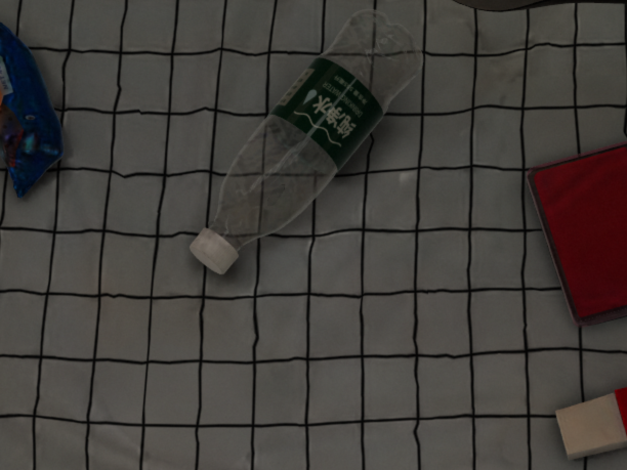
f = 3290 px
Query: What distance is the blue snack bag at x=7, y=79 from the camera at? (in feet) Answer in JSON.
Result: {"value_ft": 7.7}
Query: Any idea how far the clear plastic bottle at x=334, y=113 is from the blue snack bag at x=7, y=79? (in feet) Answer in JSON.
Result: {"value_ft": 0.8}
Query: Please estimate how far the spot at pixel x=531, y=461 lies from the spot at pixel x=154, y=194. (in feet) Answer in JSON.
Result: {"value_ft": 1.1}
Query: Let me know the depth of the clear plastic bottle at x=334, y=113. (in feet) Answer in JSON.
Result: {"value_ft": 7.5}
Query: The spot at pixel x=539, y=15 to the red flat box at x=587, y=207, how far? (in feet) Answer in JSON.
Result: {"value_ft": 0.5}
